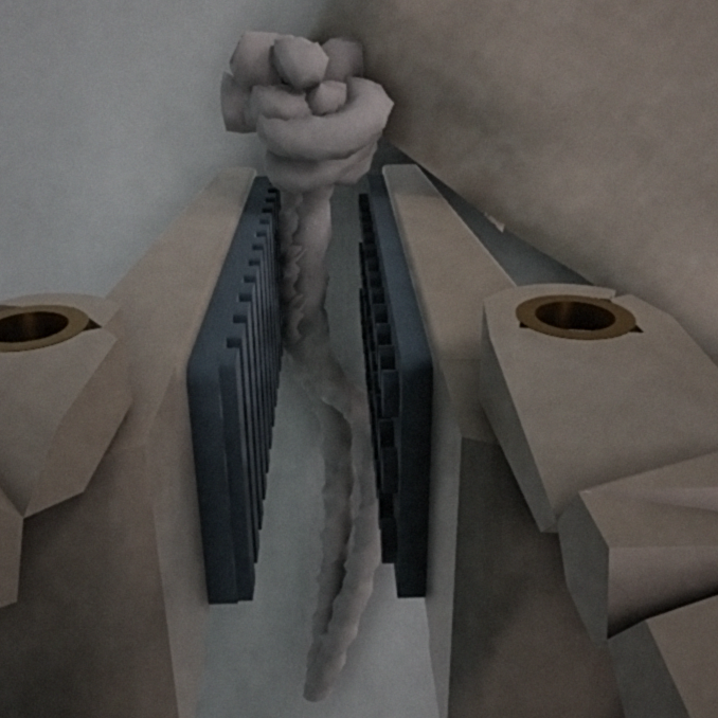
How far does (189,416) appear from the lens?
0.173 ft

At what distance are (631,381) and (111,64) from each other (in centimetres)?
11.4

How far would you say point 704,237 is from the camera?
0.274 feet

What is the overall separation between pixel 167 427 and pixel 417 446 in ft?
0.055

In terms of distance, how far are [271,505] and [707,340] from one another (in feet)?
0.245

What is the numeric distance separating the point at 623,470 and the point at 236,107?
0.060 m

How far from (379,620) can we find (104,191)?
81mm

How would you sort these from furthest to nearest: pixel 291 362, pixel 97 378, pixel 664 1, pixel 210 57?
pixel 210 57 → pixel 291 362 → pixel 664 1 → pixel 97 378

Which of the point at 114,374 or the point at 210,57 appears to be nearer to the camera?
the point at 114,374

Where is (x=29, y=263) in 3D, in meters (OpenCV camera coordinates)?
(-0.055, -0.016, 0.139)

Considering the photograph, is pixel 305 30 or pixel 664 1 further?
pixel 305 30

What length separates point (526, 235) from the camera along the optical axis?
0.280 ft

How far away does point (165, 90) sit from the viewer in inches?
4.94

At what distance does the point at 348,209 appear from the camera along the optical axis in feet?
0.398

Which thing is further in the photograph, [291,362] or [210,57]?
[210,57]

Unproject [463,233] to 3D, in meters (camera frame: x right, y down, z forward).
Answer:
(0.009, -0.011, 0.075)

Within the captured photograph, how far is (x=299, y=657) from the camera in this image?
0.141 meters

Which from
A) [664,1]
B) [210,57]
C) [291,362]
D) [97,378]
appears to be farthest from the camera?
[210,57]

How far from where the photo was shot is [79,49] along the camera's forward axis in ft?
0.420

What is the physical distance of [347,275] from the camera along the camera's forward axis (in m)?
0.124

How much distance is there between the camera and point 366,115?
0.074 m

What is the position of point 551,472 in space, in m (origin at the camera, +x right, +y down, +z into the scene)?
(0.008, 0.004, 0.033)
